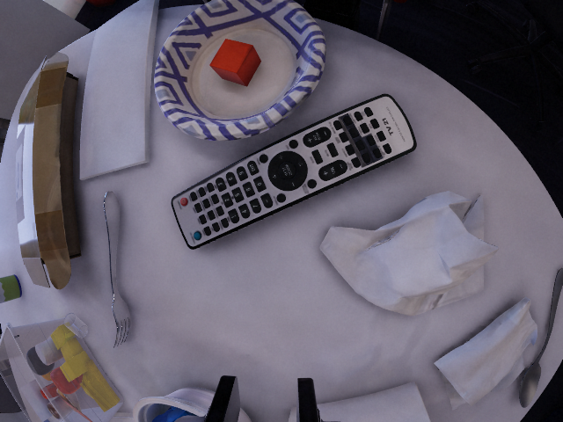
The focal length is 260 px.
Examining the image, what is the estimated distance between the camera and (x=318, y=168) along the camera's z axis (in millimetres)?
186

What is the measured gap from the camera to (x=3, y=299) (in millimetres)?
269

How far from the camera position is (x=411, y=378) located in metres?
0.20

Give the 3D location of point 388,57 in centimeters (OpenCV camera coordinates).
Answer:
(9.6, -13.9, 19.0)

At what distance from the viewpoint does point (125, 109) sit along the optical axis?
0.23m

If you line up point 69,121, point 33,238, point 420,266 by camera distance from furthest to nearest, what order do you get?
point 69,121, point 33,238, point 420,266

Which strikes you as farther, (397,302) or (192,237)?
(192,237)

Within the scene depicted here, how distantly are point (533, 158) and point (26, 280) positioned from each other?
173.7cm

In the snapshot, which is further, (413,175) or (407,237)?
(413,175)

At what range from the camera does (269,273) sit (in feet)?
0.71

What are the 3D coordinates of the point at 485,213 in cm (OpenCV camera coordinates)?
(18.1, 0.2, 18.0)

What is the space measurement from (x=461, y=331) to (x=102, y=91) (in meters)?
0.47

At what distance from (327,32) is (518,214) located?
25.1 centimetres

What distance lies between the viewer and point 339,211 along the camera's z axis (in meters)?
0.20

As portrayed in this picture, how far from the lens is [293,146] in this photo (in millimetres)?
187

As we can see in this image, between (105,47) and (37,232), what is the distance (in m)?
0.25

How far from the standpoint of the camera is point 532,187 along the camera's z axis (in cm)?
16.7
